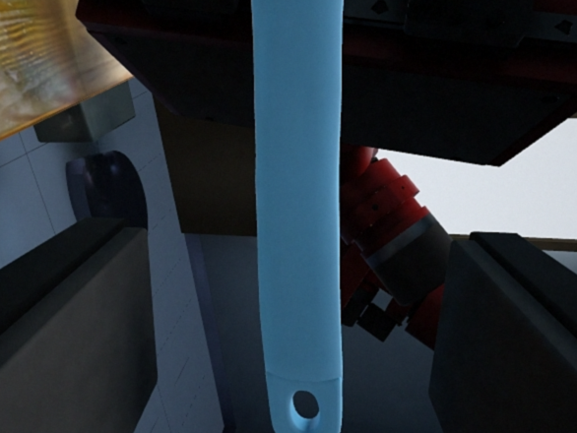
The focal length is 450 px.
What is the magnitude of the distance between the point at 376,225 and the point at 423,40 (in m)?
0.196

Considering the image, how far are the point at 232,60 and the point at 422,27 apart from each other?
0.195 ft

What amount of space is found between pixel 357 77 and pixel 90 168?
5.034 ft

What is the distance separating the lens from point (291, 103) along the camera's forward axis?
68mm

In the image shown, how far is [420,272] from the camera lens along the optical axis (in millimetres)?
290

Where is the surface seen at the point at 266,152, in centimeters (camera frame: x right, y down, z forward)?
(-0.4, -1.0, 7.1)

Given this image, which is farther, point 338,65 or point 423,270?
point 423,270

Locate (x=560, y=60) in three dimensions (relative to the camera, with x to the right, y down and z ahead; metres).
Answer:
(0.069, -0.040, 0.115)

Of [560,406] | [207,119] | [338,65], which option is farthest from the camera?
[207,119]

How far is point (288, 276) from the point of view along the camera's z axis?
0.262 feet

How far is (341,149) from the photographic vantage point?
225 mm

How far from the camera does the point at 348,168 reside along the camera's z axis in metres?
0.261

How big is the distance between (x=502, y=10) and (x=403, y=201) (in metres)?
0.200

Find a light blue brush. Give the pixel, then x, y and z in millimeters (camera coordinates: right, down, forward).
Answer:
(312,310), at (4, 17, 82)

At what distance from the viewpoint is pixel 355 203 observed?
303mm

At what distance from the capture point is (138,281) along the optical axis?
0.203 ft

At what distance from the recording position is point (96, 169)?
1.527 meters

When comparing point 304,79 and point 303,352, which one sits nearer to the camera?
point 304,79
